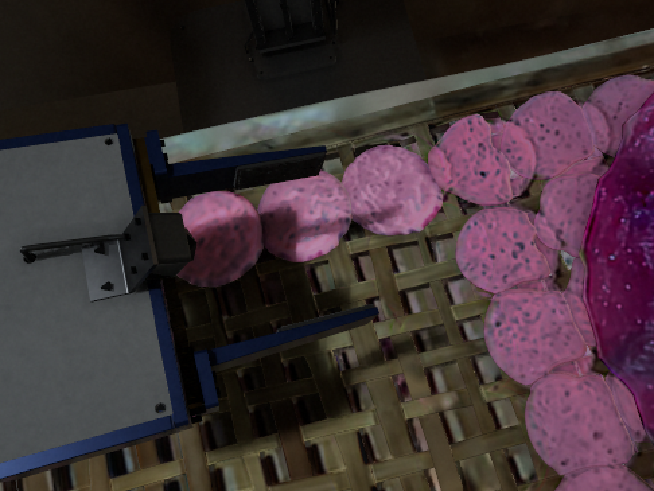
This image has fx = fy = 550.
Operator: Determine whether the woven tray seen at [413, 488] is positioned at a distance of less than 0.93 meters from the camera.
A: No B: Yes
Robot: B
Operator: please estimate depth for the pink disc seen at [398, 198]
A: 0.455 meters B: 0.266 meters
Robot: A
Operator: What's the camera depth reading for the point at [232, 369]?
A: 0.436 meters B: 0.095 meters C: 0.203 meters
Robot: A
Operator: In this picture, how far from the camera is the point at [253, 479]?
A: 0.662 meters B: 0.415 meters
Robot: B
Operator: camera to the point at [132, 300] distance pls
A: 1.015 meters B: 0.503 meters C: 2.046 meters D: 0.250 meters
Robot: D
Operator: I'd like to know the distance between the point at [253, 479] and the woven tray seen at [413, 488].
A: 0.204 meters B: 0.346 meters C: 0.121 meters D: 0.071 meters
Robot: C
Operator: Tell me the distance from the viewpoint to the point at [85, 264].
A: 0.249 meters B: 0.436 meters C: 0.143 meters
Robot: A
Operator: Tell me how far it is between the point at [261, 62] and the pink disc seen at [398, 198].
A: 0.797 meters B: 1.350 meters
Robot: A
